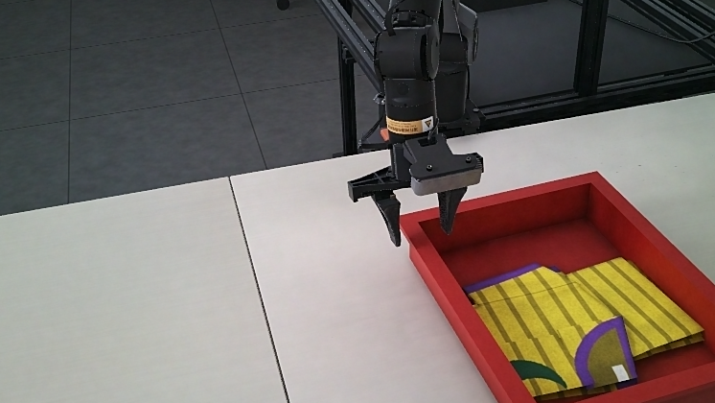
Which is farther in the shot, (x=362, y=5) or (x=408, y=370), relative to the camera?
(x=362, y=5)

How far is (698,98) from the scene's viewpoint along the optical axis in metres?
1.460

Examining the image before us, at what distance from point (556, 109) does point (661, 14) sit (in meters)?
0.393

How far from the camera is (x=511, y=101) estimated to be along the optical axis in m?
1.492

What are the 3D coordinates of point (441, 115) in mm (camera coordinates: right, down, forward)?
(129, -132, 1356)

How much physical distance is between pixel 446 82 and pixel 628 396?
1.998 ft

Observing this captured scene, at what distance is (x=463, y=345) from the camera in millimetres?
1006

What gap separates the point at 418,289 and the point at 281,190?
0.968 feet

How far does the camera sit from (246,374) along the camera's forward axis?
983mm

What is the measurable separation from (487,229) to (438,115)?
27.3 cm

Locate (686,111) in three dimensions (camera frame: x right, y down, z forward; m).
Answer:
(0.533, -0.145, 1.425)

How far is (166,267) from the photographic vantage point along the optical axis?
45.10 inches

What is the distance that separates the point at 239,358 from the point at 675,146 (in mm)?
753

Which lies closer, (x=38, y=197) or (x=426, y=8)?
(x=426, y=8)

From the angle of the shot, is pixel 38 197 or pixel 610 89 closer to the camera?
pixel 610 89

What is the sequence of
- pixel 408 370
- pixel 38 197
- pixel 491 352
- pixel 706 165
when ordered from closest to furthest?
pixel 491 352
pixel 408 370
pixel 706 165
pixel 38 197

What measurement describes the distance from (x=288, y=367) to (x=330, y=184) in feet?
1.214

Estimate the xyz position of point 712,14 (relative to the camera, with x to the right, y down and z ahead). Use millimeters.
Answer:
(686, -360, 1700)

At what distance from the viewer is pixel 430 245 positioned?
1063 mm

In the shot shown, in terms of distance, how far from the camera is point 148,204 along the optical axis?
4.149 ft

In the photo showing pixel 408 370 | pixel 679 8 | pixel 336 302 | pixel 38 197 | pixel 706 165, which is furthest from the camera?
pixel 38 197

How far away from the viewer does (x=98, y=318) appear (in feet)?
3.508

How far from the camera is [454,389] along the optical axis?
954 mm
